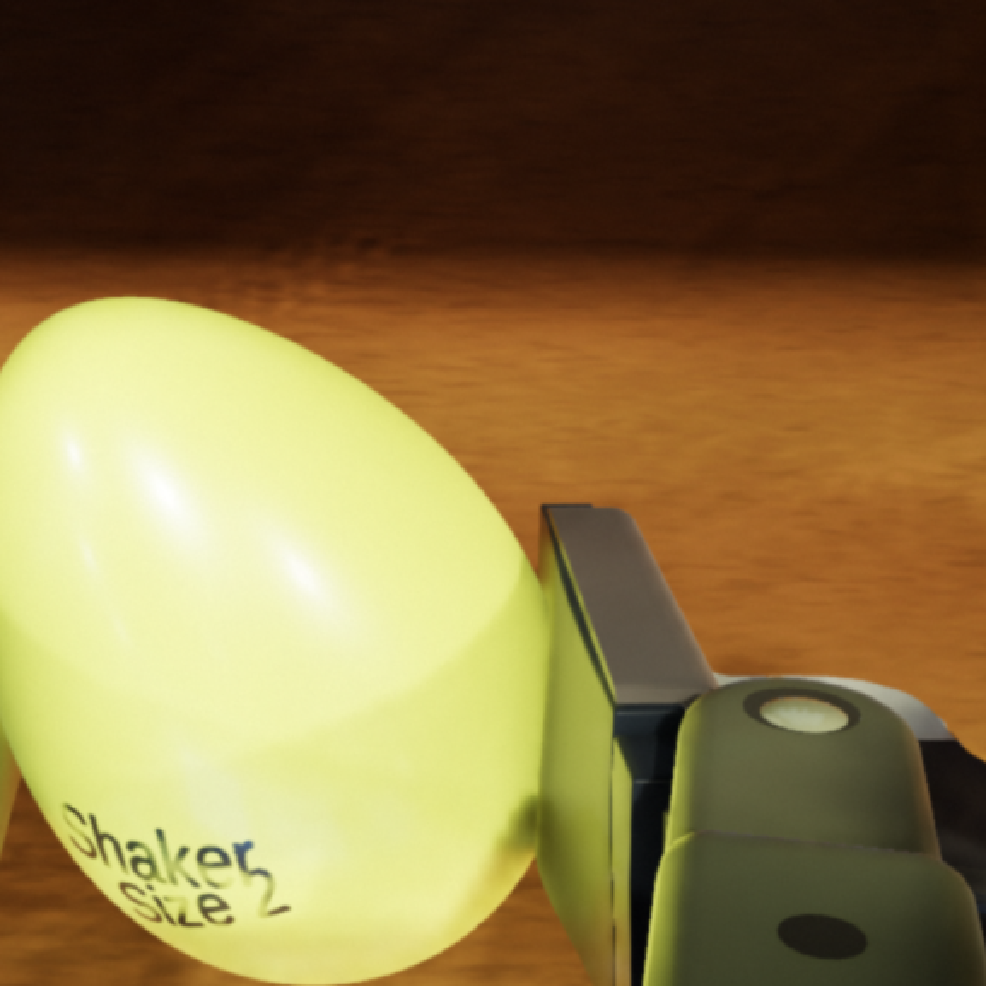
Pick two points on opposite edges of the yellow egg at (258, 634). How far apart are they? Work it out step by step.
Real size ≈ 4.3 cm
Opposite edges: (258, 326), (258, 979)
Apparent size = 979 − 326 = 653 px
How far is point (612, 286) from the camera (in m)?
0.204
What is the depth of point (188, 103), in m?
0.214
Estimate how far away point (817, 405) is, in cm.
19.8
